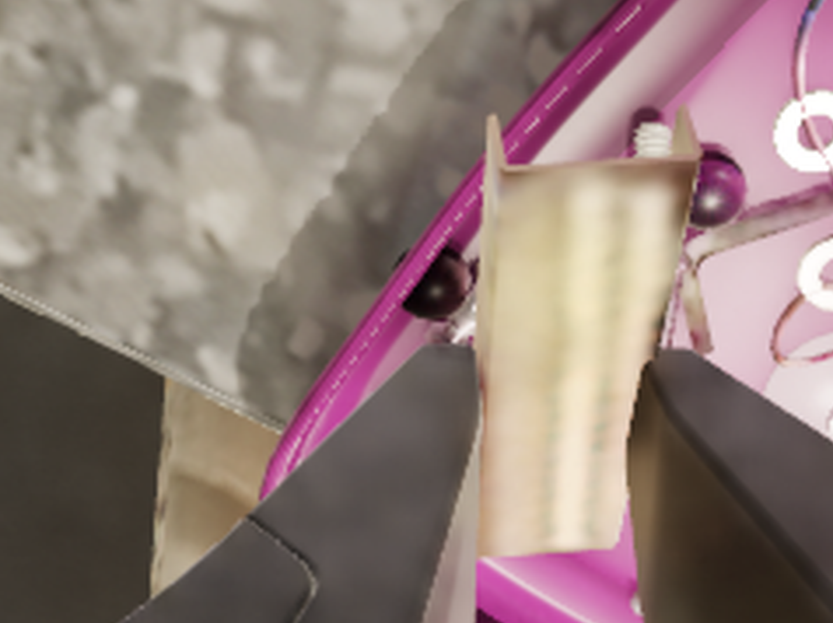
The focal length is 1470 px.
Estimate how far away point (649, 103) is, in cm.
24.8
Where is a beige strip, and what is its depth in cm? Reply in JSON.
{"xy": [544, 365], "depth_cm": 10.3}
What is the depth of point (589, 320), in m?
0.10
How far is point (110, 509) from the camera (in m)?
0.52
